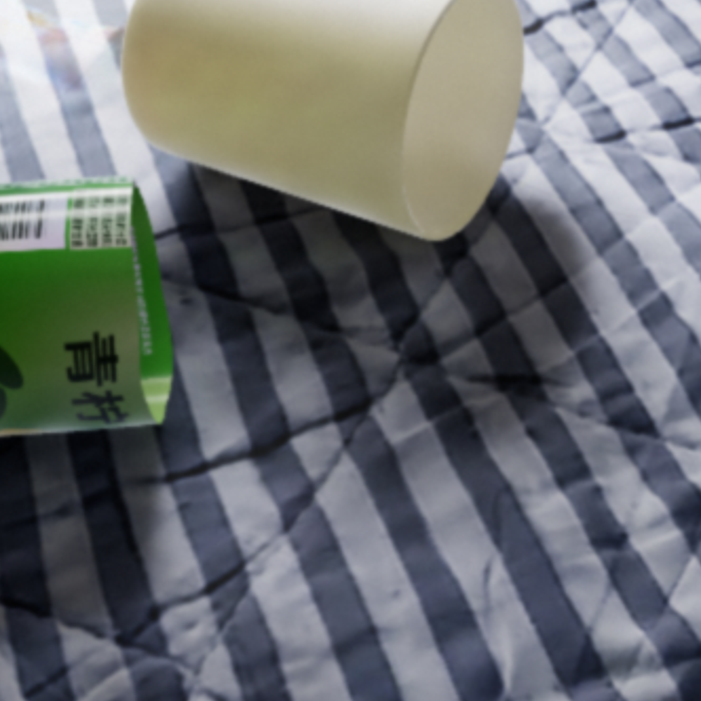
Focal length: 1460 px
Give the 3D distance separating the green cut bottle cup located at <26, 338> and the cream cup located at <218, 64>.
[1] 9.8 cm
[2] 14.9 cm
1

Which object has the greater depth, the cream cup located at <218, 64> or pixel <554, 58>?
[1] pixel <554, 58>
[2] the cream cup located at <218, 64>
1

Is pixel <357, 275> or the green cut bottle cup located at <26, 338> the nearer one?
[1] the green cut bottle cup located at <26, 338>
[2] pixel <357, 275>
1

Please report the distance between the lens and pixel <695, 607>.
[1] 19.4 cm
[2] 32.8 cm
2

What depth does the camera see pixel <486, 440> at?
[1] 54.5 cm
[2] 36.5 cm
2

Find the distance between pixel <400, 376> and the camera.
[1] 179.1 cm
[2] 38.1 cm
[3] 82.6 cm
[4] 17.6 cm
2

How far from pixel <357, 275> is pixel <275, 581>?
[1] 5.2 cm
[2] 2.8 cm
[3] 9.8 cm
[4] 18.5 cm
3

